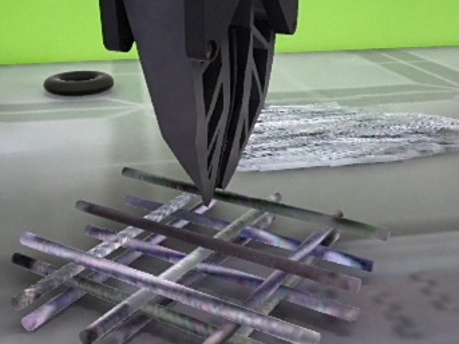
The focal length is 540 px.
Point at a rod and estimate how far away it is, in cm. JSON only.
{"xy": [380, 233], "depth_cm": 18.4}
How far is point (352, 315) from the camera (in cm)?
16.5
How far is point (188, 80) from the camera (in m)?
0.169
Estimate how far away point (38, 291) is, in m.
0.171
